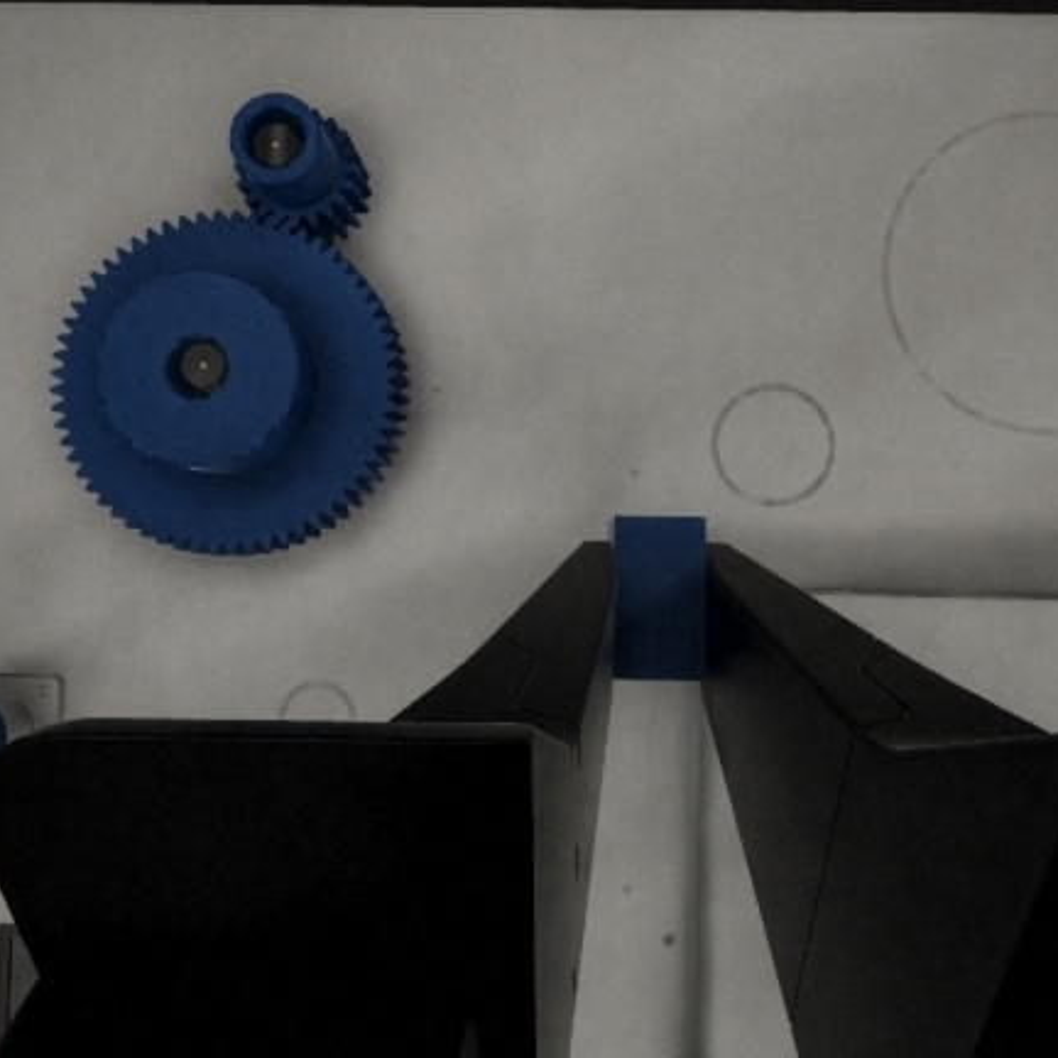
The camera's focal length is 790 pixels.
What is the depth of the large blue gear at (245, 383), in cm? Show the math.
True size ~ 6.2 cm
Endpoints: (61, 383), (410, 383)
Apparent size = 410 - 61 = 349 px
Depth = focal length * true size / apparent size = 790 * 6.2 / 349 = 14.0 cm
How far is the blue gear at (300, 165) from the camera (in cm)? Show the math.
True size ~ 2.0 cm
Endpoints: (274, 218), (323, 120)
Apparent size = sqrt((323 - 274)**2 + (218 - 120)**2) = 110 px
Depth = focal length * true size / apparent size = 790 * 2.0 / 110 = 14.4 cm
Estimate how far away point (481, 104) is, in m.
0.153
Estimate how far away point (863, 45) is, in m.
0.152
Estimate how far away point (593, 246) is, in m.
0.152
